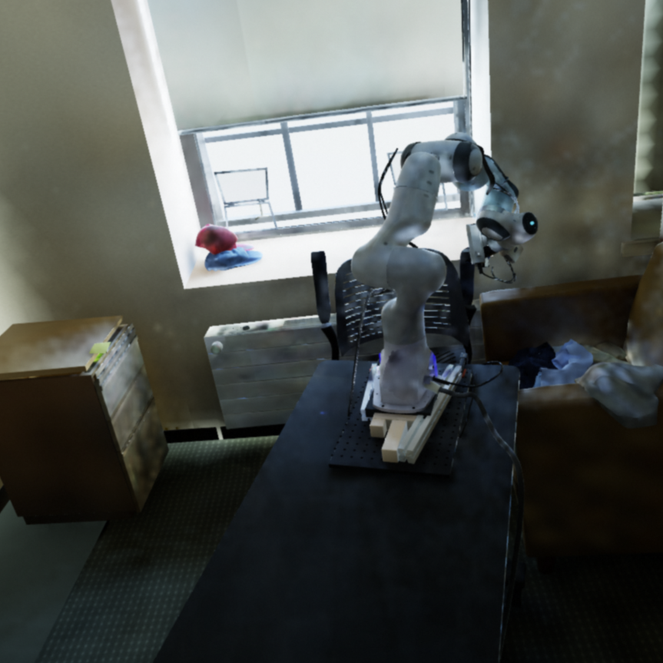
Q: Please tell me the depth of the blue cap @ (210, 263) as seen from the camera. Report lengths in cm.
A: 290 cm.
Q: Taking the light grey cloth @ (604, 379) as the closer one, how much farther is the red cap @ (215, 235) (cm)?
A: 102 cm.
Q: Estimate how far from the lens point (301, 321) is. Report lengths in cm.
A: 276 cm.
